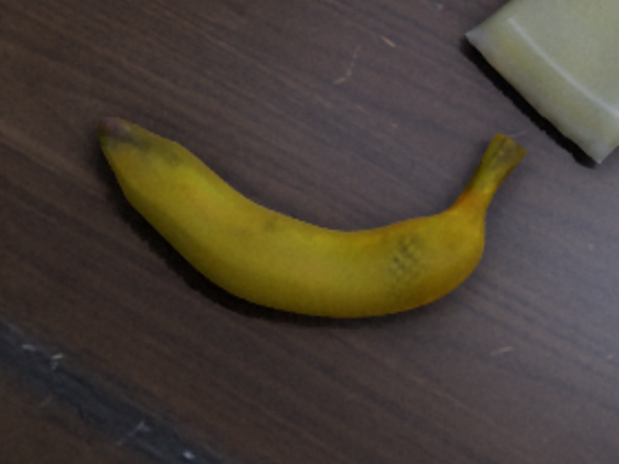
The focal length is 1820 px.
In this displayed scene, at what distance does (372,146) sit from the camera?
752 millimetres

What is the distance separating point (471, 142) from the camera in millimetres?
749

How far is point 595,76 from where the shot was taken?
0.73m

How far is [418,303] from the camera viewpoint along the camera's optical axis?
0.72 meters

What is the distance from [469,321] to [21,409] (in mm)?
186

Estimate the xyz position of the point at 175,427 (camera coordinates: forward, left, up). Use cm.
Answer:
(73.6, 5.4, -7.9)

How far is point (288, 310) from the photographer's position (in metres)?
0.72

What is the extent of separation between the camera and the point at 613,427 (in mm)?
722

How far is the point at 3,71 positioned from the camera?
0.77 metres

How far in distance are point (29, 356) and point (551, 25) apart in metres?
0.25

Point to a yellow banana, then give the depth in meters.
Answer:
(390, 279), 0.707 meters

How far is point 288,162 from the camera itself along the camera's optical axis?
2.472 feet

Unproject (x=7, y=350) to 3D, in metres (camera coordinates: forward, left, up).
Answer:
(0.747, 0.124, -0.049)
